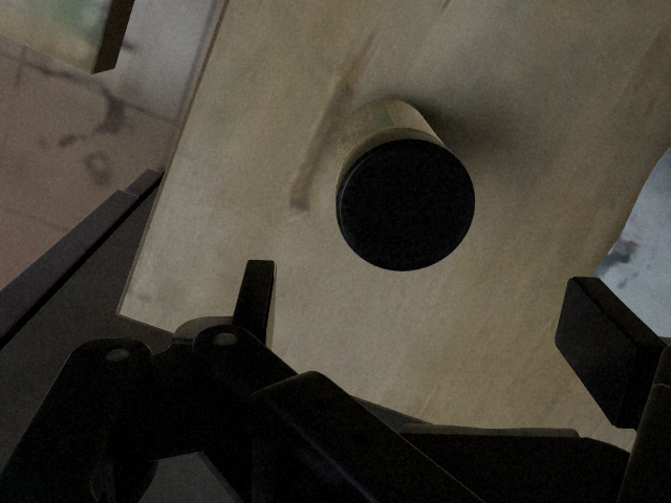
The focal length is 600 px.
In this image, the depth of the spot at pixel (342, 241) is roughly 32.5 centimeters.
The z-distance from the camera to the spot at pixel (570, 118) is 30.2 centimeters.
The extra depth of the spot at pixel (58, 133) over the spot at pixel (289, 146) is 88.9 centimeters.
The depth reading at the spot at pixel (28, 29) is 33.1 centimeters.
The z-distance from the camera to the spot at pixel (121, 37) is 36.4 centimeters.
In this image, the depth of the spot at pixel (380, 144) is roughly 20.2 centimeters.
